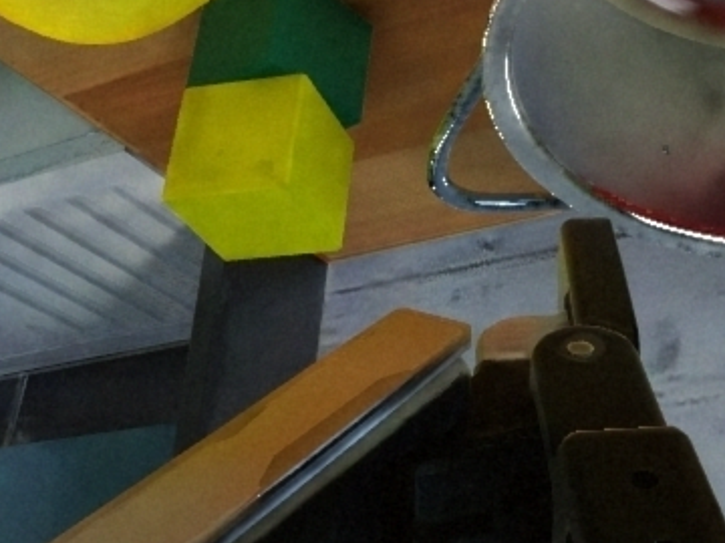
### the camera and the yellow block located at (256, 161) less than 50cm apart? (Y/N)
Y

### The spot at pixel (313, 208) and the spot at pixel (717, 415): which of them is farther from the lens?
The spot at pixel (717, 415)

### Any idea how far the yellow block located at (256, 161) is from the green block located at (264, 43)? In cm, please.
Approx. 2.8cm

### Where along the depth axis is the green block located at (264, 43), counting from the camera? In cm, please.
Approx. 25.4cm

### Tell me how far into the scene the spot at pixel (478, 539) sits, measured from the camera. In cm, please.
Approx. 12.2cm

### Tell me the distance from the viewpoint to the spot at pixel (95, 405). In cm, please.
Approx. 48.5cm

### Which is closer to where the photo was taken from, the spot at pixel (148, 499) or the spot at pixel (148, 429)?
The spot at pixel (148, 499)

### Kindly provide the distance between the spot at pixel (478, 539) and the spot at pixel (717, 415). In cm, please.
Approx. 19.4cm

